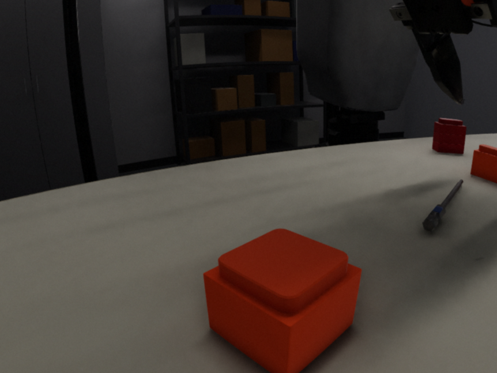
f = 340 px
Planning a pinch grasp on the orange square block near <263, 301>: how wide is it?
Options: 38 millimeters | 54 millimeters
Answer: 38 millimeters
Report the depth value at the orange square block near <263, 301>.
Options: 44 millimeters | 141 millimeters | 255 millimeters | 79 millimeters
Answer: 79 millimeters
